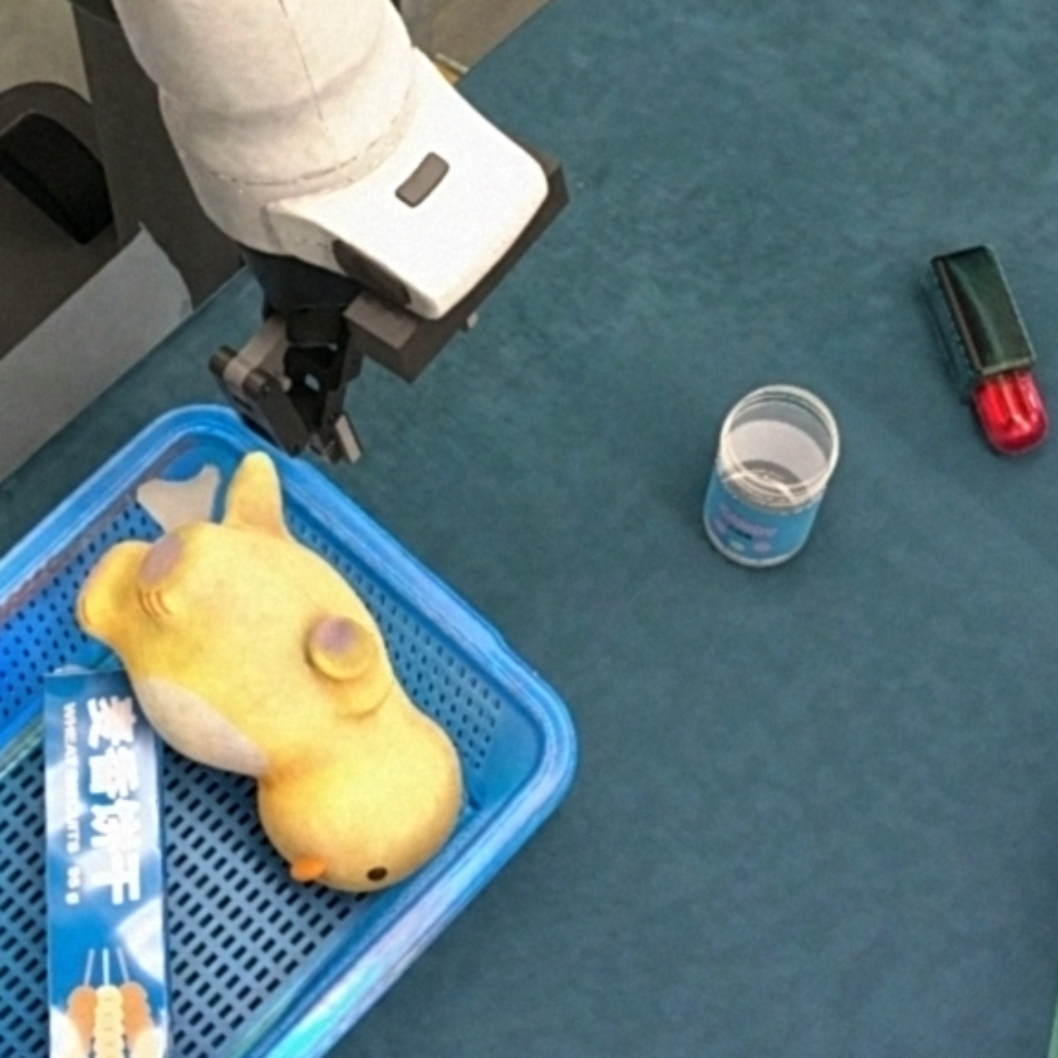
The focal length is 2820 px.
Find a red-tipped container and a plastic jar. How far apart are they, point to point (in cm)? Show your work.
Red-tipped container: at (978, 330), depth ≈ 144.4 cm
Plastic jar: at (758, 443), depth ≈ 135.7 cm
Offset across the image ≈ 13.3 cm
Depth offset = 144.4 − 135.7 = 8.7 cm
Straight-line distance = √(offset across the image² + depth offset²) = √(13.3² + 8.7²) = 15.9 cm
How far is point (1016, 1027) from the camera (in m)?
1.328
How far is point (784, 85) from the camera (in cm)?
154.6
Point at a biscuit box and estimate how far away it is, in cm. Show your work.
Pixel: (81, 777)
Edge pixels: (47, 905), (168, 901)
Size in pixels = √((168 − 47)² + (905 − 901)²) = 121 px
Real size ≈ 5.5 cm
Distance = focal length × real size / size in pixels = 2820 × 5.5 / 121 = 128.2 cm
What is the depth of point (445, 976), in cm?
133.3
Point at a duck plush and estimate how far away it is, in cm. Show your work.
Pixel: (238, 630)
Edge pixels: (139, 487), (394, 883)
Size in pixels = √((394 − 139)² + (883 − 487)²) = 471 px
Real size ≈ 21.9 cm
Distance = focal length × real size / size in pixels = 2820 × 21.9 / 471 = 131.1 cm
